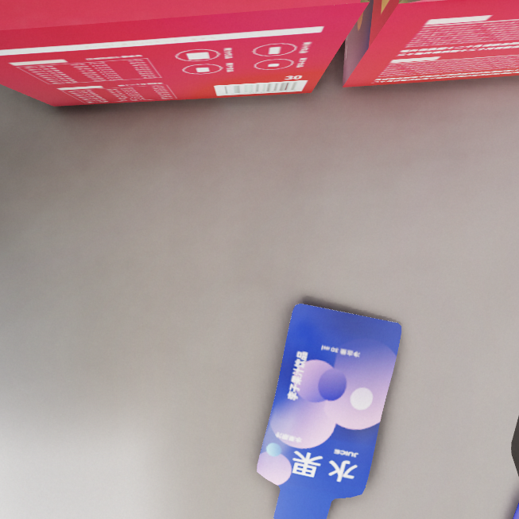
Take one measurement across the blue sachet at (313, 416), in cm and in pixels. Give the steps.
Physical span ≈ 6.5 cm
Edges: (271, 407), (378, 431)
Span in pixels = sqrt((378 - 271)^2 + (431 - 407)^2) = 110 px
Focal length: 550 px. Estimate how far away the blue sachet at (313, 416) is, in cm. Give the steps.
Depth = focal length * physical span / span in pixels = 550 * 6.5 / 110 = 32.5 cm
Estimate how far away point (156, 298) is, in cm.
32.0
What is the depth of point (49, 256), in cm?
31.5
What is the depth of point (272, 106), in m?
0.30
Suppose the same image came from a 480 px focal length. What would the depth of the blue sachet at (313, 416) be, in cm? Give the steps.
Depth = focal length * physical span / span in pixels = 480 * 6.5 / 110 = 28.4 cm
